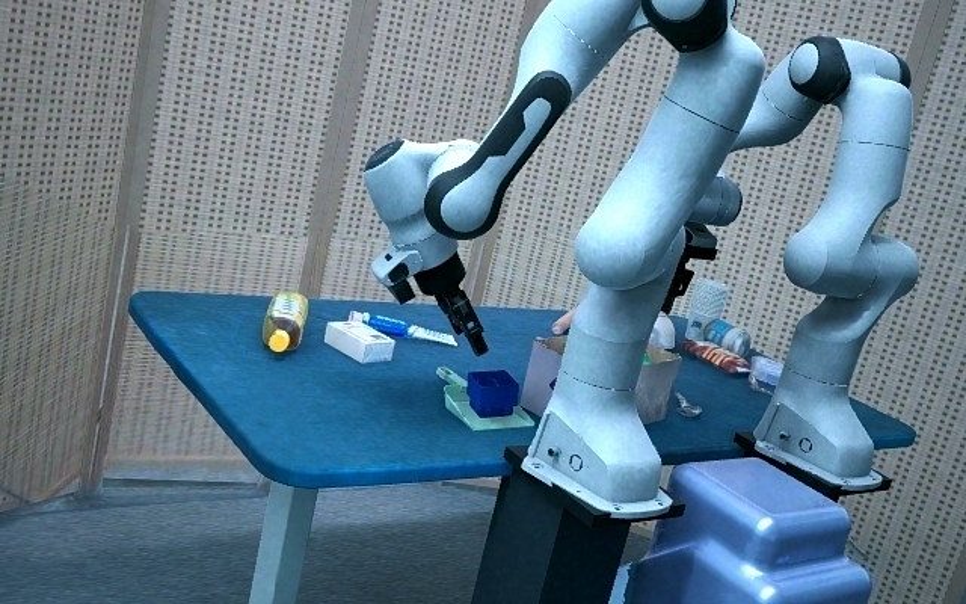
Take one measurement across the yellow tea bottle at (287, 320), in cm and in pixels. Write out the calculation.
Actual size ≈ 6.3 cm
Edges: (265, 315), (303, 324)
Apparent size = √((303 - 265)² + (324 - 315)²) = 39 px
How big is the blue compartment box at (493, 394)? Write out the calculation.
Actual size ≈ 8.5 cm
Edges: (466, 394), (517, 394)
Apparent size = 517 - 466 = 51 px
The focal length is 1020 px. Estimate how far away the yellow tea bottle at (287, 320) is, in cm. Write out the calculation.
Depth = focal length × actual size / apparent size = 1020 × 6.3 / 39 = 164.8 cm
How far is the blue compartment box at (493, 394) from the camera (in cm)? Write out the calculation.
Depth = focal length × actual size / apparent size = 1020 × 8.5 / 51 = 170.0 cm
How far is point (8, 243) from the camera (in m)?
2.10
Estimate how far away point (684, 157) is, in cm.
128.6
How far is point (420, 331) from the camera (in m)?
1.92
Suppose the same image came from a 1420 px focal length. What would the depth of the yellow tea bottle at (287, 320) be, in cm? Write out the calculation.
Depth = focal length × actual size / apparent size = 1420 × 6.3 / 39 = 229.4 cm
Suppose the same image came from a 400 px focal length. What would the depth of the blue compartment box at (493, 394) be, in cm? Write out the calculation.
Depth = focal length × actual size / apparent size = 400 × 8.5 / 51 = 66.7 cm
